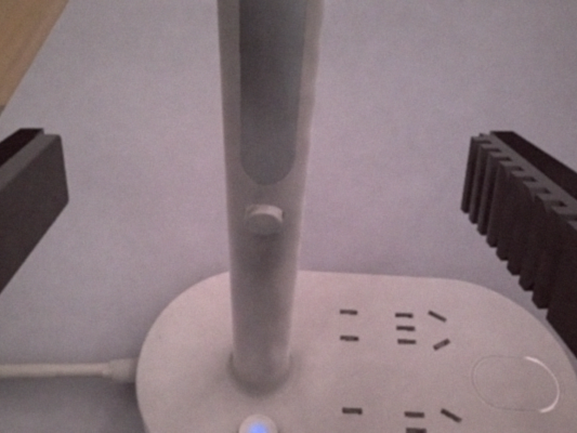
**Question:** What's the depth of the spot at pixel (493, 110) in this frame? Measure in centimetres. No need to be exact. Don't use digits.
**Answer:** forty centimetres

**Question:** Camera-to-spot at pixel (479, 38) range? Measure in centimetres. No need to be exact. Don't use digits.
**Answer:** forty-five centimetres

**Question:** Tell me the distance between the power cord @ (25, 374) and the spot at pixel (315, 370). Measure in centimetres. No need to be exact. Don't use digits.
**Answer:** twelve centimetres

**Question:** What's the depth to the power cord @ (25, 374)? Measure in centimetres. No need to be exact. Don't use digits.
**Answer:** twenty-six centimetres

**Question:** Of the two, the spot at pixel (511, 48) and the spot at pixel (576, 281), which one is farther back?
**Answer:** the spot at pixel (511, 48)

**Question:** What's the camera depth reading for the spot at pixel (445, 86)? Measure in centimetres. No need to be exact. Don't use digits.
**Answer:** forty-two centimetres

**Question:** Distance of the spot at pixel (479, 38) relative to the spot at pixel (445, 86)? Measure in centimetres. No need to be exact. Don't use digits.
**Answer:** six centimetres

